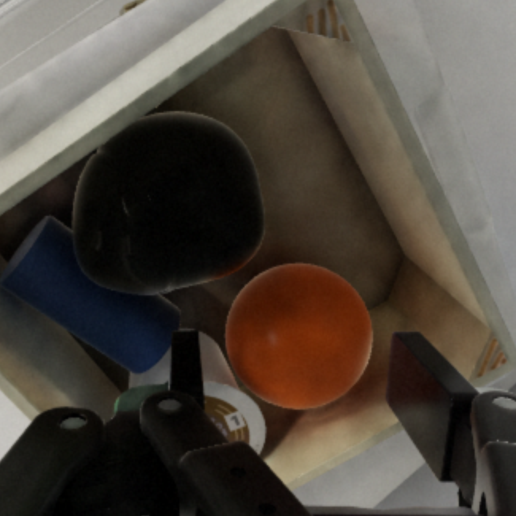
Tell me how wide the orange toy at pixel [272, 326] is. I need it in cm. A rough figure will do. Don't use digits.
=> Five centimetres
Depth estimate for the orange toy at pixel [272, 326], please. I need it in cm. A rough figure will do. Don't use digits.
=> Nineteen centimetres
